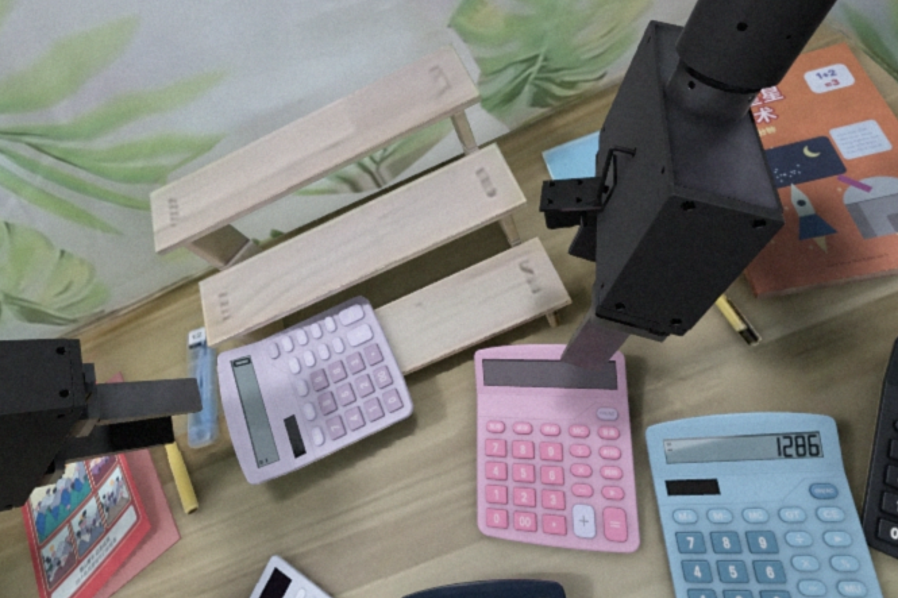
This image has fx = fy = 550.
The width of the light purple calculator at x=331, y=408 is 14.9 centimetres.
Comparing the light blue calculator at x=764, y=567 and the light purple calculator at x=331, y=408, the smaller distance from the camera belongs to the light blue calculator.
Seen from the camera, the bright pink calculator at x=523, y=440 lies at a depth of 44.1 centimetres.
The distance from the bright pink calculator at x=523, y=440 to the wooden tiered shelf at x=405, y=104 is 28.6 centimetres.
